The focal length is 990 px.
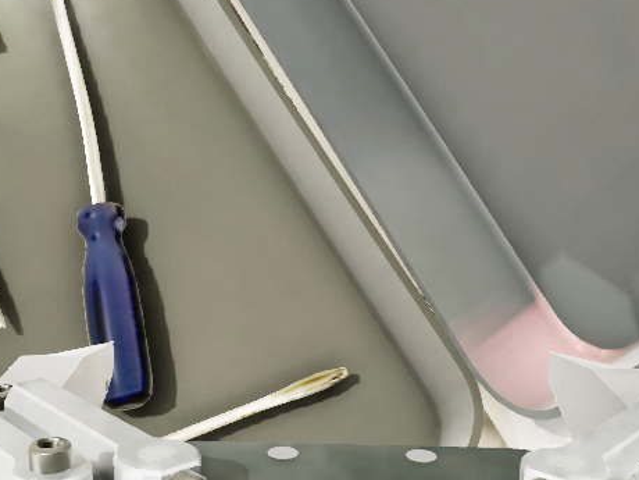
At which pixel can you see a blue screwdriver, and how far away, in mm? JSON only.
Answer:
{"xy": [107, 288], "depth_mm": 364}

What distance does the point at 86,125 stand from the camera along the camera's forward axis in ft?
1.29

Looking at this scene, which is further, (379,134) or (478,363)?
(379,134)

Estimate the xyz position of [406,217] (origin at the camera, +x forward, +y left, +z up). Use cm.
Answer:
(36.7, -3.2, 0.8)

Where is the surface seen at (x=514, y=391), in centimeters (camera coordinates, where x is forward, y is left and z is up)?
(34.6, -6.8, -5.3)

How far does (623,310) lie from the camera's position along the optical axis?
1.121 ft

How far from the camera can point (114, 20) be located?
1.397 feet

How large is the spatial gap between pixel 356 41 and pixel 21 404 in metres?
0.28

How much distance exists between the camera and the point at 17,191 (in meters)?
0.39

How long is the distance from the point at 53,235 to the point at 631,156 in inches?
8.63

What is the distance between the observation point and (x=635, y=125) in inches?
12.16

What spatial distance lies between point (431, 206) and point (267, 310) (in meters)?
0.08

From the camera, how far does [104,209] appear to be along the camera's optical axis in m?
0.38

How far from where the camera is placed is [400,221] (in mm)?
365

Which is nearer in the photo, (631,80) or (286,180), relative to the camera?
(631,80)

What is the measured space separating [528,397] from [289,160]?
13.5 cm

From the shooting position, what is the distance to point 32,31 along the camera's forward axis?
1.372 feet

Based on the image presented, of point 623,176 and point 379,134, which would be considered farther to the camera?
point 379,134
